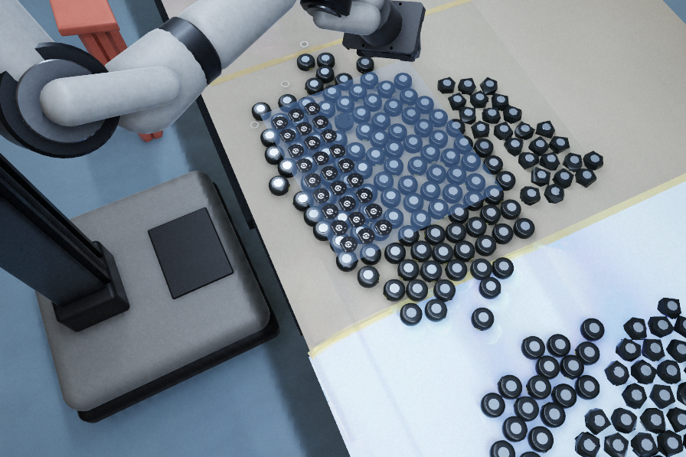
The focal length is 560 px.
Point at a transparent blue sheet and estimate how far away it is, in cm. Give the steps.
Location: (419, 181)
Edges: (301, 191), (451, 118)
Size in the image = √((451 - 301)² + (191 - 118)²) = 167 px
Real size ≈ 25.7 cm
Depth = focal length × real size / size in the image = 560 × 25.7 / 167 = 86.2 cm
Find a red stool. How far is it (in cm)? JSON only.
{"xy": [73, 15], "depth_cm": 133.0}
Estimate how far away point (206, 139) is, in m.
1.751
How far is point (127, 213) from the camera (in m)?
1.401
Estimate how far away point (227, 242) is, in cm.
137.9
